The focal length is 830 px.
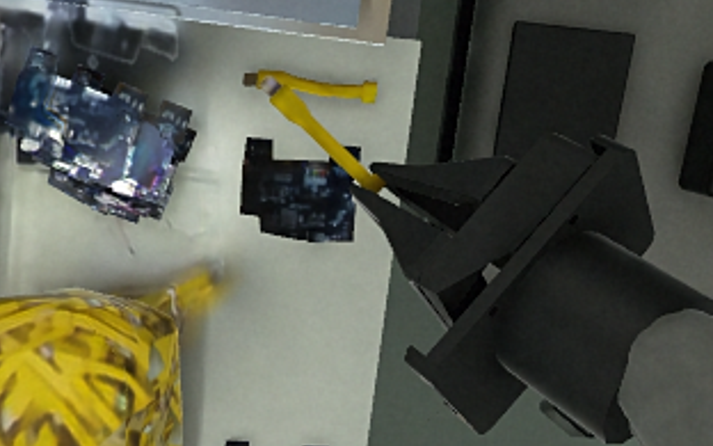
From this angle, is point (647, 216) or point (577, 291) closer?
point (577, 291)

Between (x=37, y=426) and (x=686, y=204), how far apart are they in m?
0.944

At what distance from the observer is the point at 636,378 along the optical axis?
24.4 centimetres

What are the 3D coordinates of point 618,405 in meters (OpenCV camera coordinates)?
(0.081, 0.057, 0.258)

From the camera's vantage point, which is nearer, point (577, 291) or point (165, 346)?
point (577, 291)

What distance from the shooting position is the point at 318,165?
43.4 centimetres

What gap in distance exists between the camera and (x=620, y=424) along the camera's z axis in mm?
268

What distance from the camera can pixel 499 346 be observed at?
284 millimetres

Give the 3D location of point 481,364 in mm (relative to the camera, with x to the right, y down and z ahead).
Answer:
(43, 50, 286)

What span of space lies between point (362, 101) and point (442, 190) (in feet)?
0.430

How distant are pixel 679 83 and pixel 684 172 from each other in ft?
0.358

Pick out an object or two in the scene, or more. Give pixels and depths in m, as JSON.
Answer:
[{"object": "blue circuit board", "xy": [90, 126], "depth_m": 0.401}, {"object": "yellow flat cable", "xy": [289, 108], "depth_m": 0.342}]

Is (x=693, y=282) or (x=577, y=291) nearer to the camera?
(x=577, y=291)

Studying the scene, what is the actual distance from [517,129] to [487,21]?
13.5 cm

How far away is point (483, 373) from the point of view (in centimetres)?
29.0

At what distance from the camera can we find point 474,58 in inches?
42.36

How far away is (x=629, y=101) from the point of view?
3.533ft

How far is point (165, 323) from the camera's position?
0.418m
